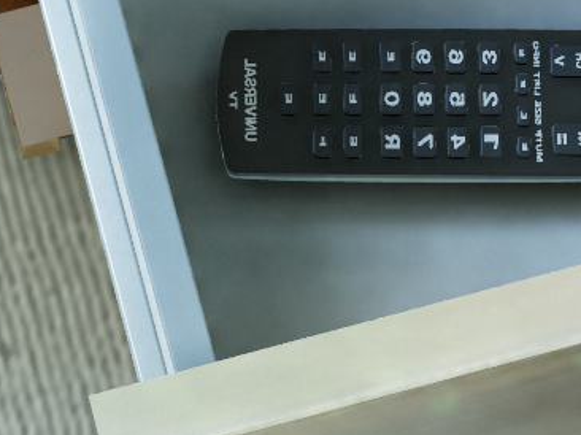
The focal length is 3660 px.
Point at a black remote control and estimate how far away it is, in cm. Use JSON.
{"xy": [316, 119], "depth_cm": 116.3}
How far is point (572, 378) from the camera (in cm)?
103.1
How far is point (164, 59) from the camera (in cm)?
119.5
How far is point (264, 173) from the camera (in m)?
1.16
